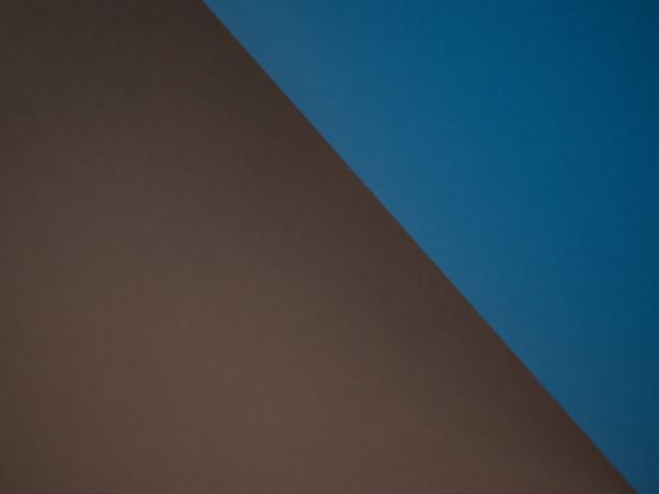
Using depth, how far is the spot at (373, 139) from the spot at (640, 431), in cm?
16.2 centimeters.
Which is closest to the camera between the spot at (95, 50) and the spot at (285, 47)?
The spot at (285, 47).
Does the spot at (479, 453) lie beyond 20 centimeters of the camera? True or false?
True.
